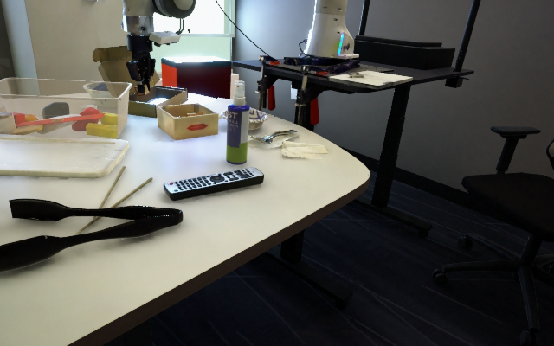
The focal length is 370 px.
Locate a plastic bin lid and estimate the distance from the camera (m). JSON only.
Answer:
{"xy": [86, 163], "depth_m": 0.797}

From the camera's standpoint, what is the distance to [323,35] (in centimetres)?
128.3

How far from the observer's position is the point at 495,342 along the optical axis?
1412 millimetres

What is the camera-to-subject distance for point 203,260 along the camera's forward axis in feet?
1.795

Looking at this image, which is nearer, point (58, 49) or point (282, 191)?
point (282, 191)

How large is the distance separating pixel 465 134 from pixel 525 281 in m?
1.063

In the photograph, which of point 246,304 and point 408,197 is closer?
point 246,304

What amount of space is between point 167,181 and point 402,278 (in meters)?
1.333

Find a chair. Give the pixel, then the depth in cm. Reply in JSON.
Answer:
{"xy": [531, 204], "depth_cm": 139.5}

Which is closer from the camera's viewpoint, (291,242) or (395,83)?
(395,83)

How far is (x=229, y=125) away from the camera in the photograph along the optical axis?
2.766ft

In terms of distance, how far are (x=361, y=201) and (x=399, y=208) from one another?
0.311m

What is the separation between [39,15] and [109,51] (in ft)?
4.268

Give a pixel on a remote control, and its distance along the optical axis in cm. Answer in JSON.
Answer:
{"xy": [257, 176], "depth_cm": 77.6}

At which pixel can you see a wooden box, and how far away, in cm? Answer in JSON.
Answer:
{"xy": [184, 125], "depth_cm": 99.5}

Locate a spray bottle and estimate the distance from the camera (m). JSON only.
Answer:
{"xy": [237, 147], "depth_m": 0.858}

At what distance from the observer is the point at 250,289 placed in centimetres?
156.9

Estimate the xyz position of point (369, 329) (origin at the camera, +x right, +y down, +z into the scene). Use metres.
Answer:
(0.356, 0.603, 1.423)

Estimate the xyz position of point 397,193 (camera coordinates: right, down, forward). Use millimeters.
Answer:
(833, 140, 2545)

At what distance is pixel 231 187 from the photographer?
0.751 meters

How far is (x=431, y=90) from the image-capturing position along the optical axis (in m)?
2.411

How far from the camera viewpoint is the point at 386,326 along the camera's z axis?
1442 mm
